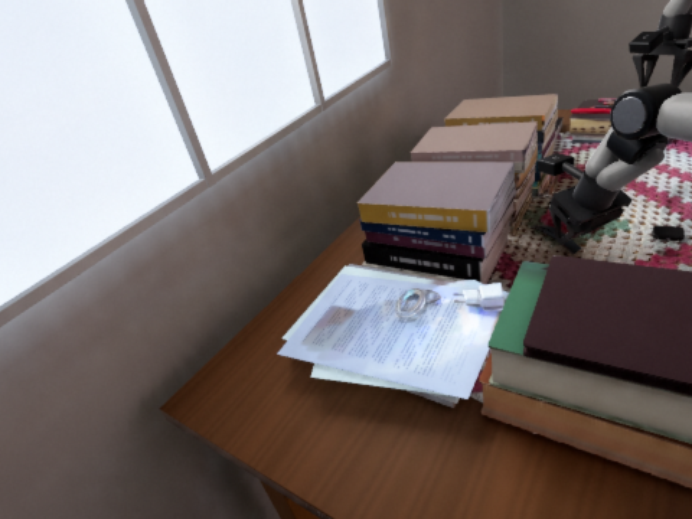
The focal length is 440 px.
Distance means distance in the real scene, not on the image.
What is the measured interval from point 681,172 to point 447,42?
1.078 meters

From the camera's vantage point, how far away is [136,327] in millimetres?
725

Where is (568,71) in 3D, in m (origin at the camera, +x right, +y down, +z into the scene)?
(1.156, -0.981, 2.361)

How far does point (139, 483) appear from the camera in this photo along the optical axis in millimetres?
768

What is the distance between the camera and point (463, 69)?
6.387ft

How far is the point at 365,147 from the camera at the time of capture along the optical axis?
1.304 m

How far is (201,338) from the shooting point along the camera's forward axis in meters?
0.850

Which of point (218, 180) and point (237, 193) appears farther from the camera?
point (237, 193)

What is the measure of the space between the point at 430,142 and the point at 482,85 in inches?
59.33

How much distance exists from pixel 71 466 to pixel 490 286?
693 mm

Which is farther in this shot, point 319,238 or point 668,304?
point 319,238

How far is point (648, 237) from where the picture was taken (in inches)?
31.83

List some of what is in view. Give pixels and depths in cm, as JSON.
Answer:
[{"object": "paperback", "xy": [440, 188], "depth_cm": 77.2}, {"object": "dark brown diary", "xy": [666, 338], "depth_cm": 43.9}, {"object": "thick book", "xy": [646, 414], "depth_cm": 44.7}]

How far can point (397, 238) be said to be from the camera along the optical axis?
2.662ft

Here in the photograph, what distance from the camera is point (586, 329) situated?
46.7 cm

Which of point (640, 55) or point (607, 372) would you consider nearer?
point (607, 372)

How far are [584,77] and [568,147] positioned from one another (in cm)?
150.2

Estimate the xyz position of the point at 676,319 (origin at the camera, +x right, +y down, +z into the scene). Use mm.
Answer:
(328, 60, 456)
